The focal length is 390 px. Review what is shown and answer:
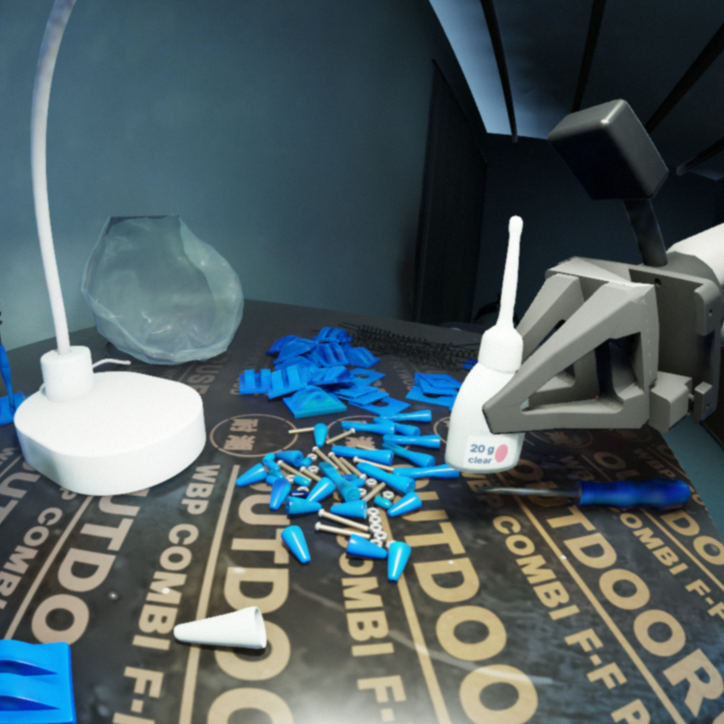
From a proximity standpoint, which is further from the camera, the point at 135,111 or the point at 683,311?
the point at 135,111

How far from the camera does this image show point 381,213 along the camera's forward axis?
1.619 meters

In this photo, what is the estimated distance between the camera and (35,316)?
1.505 feet

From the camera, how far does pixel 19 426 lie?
179 mm

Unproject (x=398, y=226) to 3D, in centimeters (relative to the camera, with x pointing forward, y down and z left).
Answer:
(184.1, -66.8, -17.2)

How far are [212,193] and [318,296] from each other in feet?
1.900

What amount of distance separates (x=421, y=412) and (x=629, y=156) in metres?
0.228

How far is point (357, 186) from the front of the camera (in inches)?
53.80

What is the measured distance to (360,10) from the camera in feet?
3.381

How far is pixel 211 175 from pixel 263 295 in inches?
14.30

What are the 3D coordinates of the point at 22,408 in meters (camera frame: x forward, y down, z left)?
(0.201, 0.028, 0.241)

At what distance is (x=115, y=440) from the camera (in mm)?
183

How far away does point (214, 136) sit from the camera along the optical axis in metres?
0.712

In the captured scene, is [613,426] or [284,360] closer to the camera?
[613,426]

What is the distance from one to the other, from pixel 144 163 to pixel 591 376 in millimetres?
760

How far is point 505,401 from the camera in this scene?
0.146m

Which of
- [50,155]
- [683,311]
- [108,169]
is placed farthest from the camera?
[108,169]
